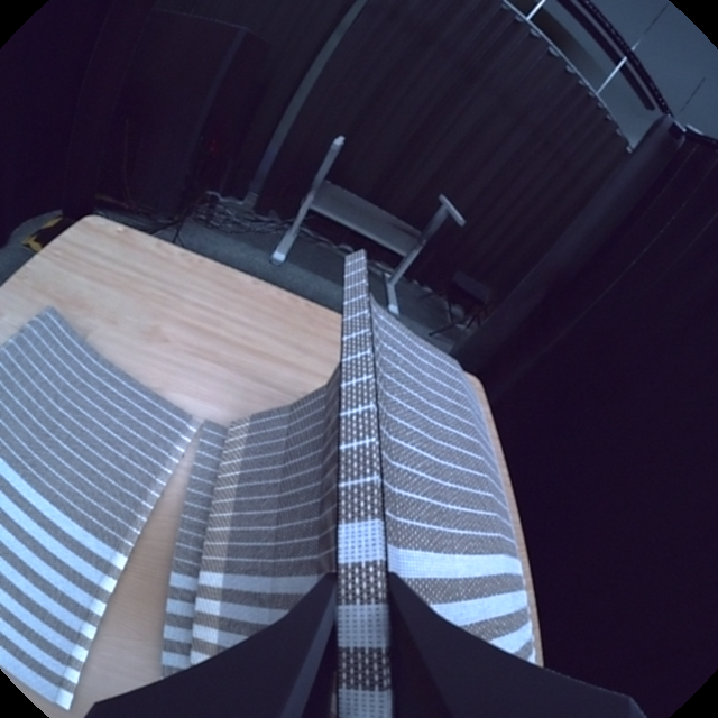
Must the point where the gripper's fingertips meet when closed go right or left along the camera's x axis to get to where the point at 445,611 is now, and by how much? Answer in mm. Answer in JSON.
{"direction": "right", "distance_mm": 34}

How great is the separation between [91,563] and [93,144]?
1.580 metres

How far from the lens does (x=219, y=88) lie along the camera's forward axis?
0.980m

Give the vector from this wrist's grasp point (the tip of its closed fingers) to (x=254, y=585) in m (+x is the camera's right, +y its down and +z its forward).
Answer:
(-0.072, 0.087, 0.099)

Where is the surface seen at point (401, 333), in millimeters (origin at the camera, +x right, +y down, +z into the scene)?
(28, -17, 214)

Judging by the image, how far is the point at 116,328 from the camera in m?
0.295

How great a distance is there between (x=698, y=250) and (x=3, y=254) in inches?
116.61

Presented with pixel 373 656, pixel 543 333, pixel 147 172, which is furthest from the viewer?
pixel 543 333

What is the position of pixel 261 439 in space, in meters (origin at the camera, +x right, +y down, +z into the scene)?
(-0.084, 0.069, 0.269)

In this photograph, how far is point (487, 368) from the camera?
1.881m

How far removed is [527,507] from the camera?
4.317ft

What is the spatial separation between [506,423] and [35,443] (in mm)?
1777

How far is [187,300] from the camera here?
0.380m

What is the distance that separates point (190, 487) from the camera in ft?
0.791

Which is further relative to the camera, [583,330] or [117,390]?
[583,330]

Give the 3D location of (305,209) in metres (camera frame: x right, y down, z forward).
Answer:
(-0.316, -0.888, 1.783)

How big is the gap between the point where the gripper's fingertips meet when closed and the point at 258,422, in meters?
0.226

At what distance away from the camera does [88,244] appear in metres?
0.333

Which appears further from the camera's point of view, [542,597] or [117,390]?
[542,597]

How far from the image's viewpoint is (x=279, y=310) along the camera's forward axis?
18.23 inches

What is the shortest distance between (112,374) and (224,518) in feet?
0.590

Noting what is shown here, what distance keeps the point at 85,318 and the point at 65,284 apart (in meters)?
0.069

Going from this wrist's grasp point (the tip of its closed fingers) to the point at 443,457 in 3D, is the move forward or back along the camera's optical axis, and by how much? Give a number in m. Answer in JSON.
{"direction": "forward", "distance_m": 0.085}

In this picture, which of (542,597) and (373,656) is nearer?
(373,656)

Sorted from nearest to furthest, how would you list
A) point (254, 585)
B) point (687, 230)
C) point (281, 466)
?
point (254, 585)
point (281, 466)
point (687, 230)

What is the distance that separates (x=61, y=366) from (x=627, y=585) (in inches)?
64.16

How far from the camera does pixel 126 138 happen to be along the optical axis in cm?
101.9
